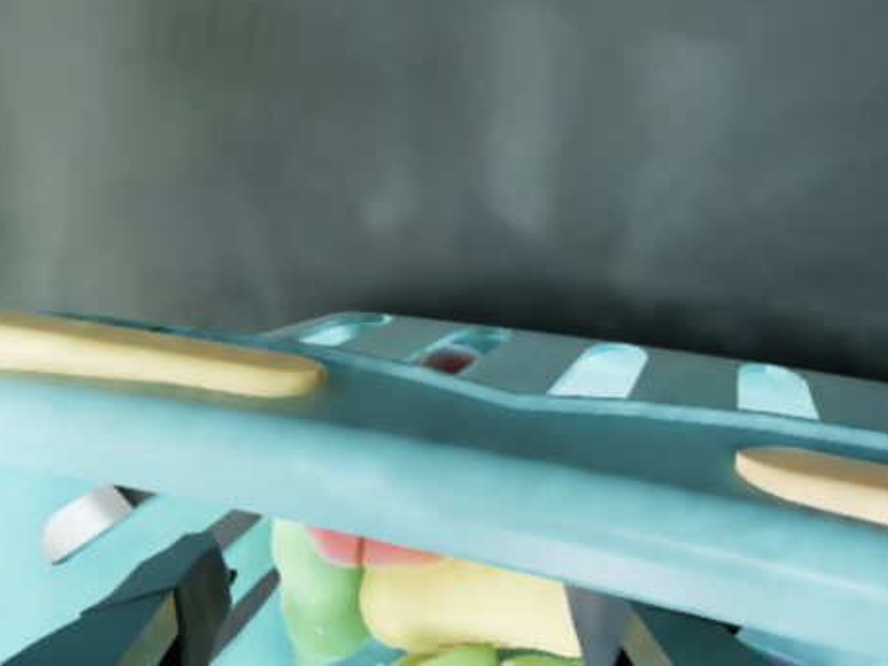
Distance from the claw tips to the spot at (315, 68) is estimated at 12.1 centimetres.
The hand-frame displacement from the fingertips to the spot at (854, 275) is 10.0 centimetres right, 4.9 centimetres up and 3.0 centimetres forward.
To center the spot at (475, 356) on the tool axis, the gripper moves 1.9 centimetres right and 2.7 centimetres up.
The depth of the spot at (475, 356) is 20.9 centimetres.
